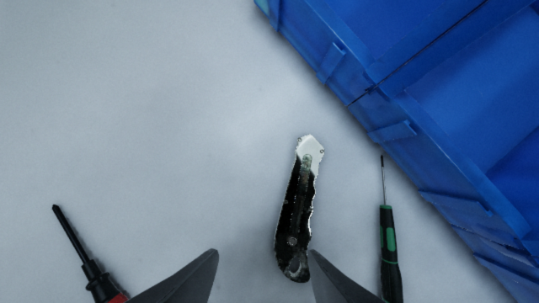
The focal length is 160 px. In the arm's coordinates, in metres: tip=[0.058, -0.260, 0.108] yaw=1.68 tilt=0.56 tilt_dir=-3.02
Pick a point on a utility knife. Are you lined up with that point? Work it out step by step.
Utility knife: at (298, 239)
Where the gripper would land: (265, 218)
Gap right in the image ≈ 0.032 m
Gap up in the image ≈ -0.018 m
Image right, in the arm's axes = (cos(yaw), sin(yaw)) = (cos(1.68), sin(1.68)) = (-0.109, 0.994)
Image up, in the arm's axes = (-sin(yaw), cos(yaw)) = (-0.994, -0.109)
Move = gap right × image right + gap up × image up = 0.032 × (-0.109, 0.994) + (-0.018) × (-0.994, -0.109) = (0.014, 0.034) m
Goal = tip + move = (0.058, -0.260) + (0.014, 0.034) = (0.072, -0.226) m
Length of the move = √(0.014² + 0.034²) = 0.037 m
Lined up (within 0.02 m)? 0.037 ≥ 0.02, so no
